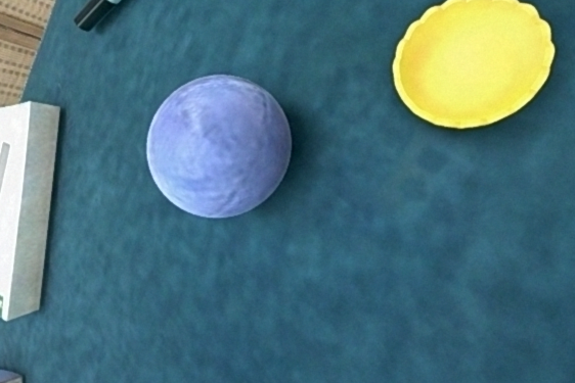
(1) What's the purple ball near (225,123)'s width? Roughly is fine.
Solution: roughly 6 cm
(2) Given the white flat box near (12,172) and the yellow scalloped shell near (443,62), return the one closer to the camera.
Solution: the yellow scalloped shell
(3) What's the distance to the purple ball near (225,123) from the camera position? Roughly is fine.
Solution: roughly 10 cm
